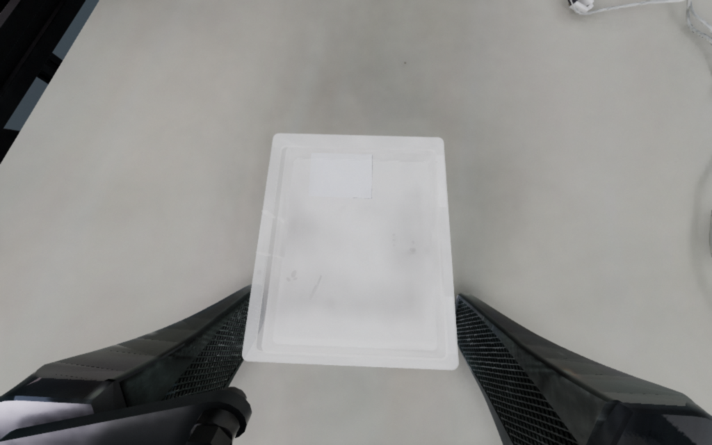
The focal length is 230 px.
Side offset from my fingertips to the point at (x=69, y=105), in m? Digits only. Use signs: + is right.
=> -0.200
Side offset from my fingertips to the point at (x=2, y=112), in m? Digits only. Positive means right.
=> -0.317
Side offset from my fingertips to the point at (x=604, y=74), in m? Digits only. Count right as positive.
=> +0.172
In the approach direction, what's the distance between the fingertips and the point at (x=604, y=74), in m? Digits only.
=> 0.084
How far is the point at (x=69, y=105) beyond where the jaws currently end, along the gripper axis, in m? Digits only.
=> 0.069
